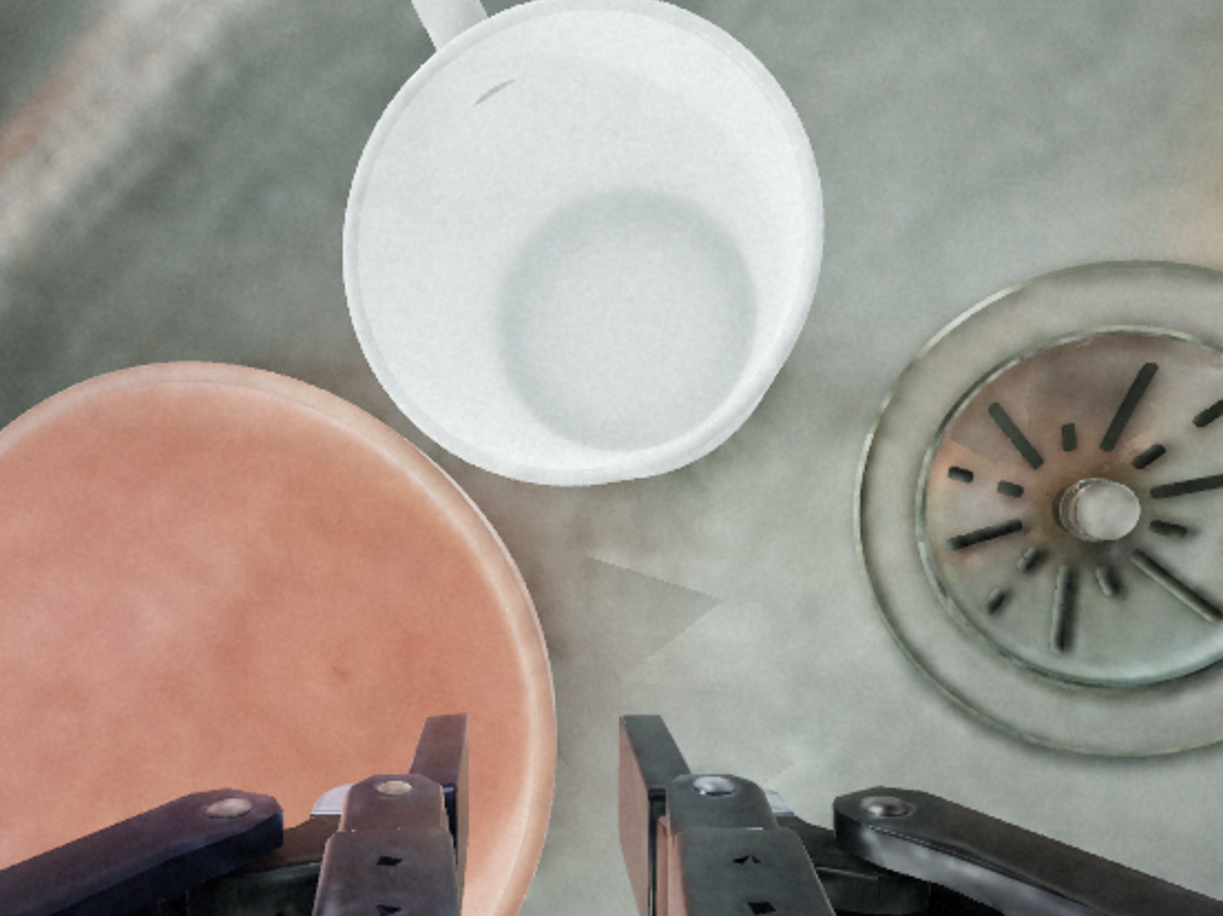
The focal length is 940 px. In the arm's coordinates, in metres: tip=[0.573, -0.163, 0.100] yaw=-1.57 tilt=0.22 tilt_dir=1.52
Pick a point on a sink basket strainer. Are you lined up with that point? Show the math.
Sink basket strainer: at (1155, 565)
Going straight down, the gripper lands at: (611, 668)
Offset right in the image ≈ 0.133 m
Offset up in the image ≈ 0.028 m
Image right, in the arm's axes = (cos(yaw), sin(yaw)) = (cos(-1.57), sin(-1.57)) = (0.001, -1.000)
Image up, in the arm's axes = (-sin(yaw), cos(yaw)) = (1.000, 0.001)
Move = offset right × image right + offset up × image up = 0.133 × (0.001, -1.000) + 0.028 × (1.000, 0.001) = (0.028, -0.133) m
Goal = tip + move = (0.573, -0.163) + (0.028, -0.133) = (0.601, -0.296) m
Length of the move = √(0.028² + (-0.133)²) = 0.136 m
Lined up (within 0.02 m)? 0.136 ≥ 0.02, so no
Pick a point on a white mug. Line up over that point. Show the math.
White mug: at (527, 273)
Going straight down, the gripper lands at: (611, 668)
Offset right in the image ≈ -0.021 m
Offset up in the image ≈ 0.101 m
Image right, in the arm's axes = (cos(yaw), sin(yaw)) = (cos(-1.57), sin(-1.57)) = (0.001, -1.000)
Image up, in the arm's axes = (-sin(yaw), cos(yaw)) = (1.000, 0.001)
Move = offset right × image right + offset up × image up = -0.021 × (0.001, -1.000) + 0.101 × (1.000, 0.001) = (0.101, 0.021) m
Goal = tip + move = (0.573, -0.163) + (0.101, 0.021) = (0.674, -0.142) m
Length of the move = √(0.101² + 0.021²) = 0.103 m
Lined up to begin with (within 0.02 m)? 0.103 ≥ 0.02, so no
